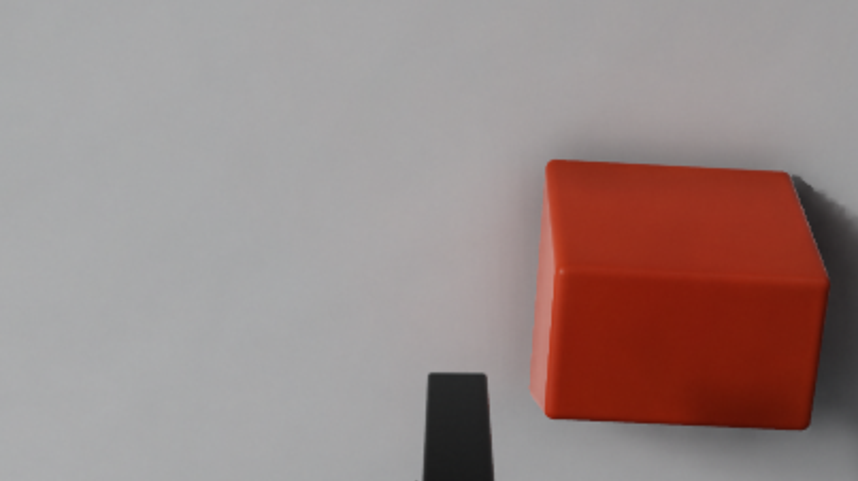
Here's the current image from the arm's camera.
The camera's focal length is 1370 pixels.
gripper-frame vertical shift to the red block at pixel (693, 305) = Up 9 millimeters.
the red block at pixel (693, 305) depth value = 196 millimeters.
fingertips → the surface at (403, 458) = 79 millimeters.
